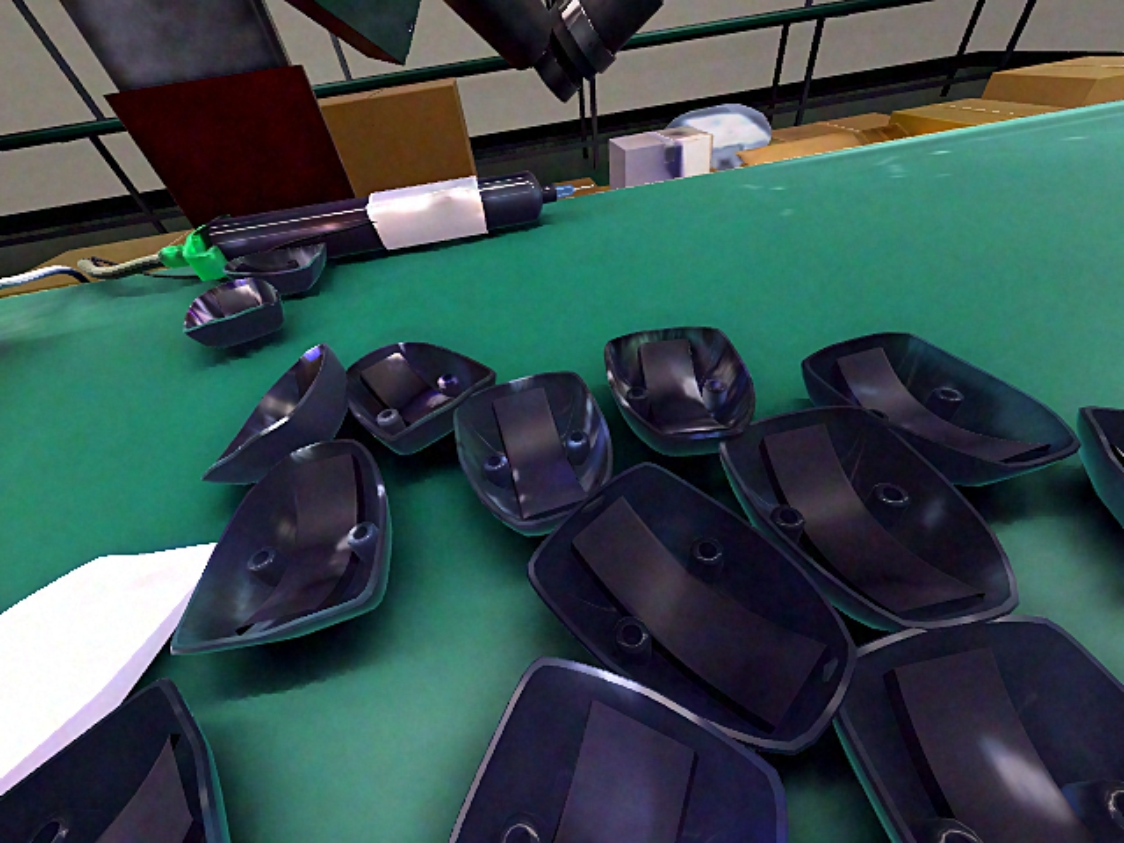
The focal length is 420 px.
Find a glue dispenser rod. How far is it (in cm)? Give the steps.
Position in the image: (508, 199)
Edge pixels: (160, 260), (554, 186)
Size in pixels = √((554 − 160)² + (260 − 186)²) = 401 px
True size ≈ 21.8 cm
Distance = focal length × true size ÷ size in pixels = 420 × 21.8 ÷ 401 = 22.8 cm
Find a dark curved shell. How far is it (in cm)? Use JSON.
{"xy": [951, 561], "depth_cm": 6.9}
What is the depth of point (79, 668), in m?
0.072
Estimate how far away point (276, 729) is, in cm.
7.0
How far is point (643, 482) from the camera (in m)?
0.083
